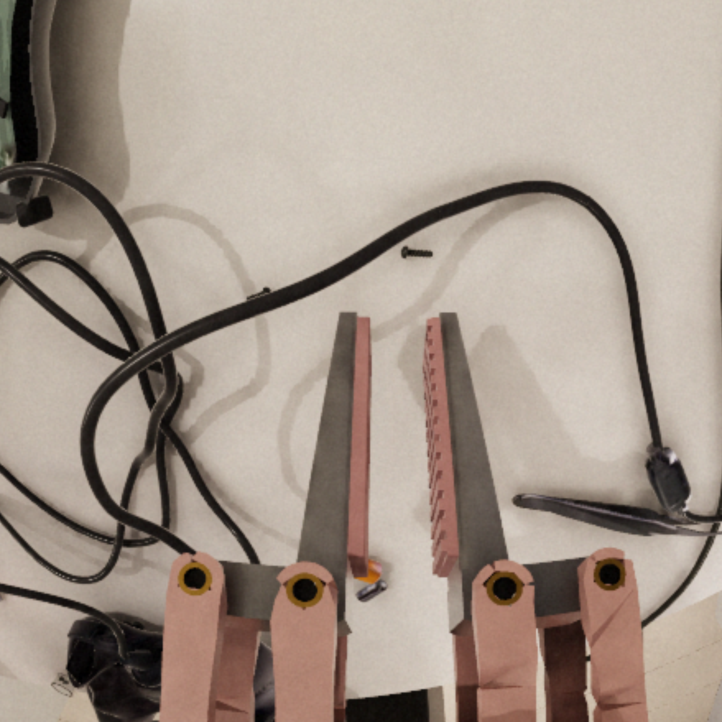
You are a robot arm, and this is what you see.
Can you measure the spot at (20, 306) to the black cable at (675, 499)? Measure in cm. 26.2 centimetres.
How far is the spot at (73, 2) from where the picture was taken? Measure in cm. 11.7 centimetres.
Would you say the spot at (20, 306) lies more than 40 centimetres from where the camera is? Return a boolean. False
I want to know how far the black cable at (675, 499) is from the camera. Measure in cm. 17.2 centimetres.
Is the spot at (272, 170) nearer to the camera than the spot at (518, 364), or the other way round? The spot at (272, 170).
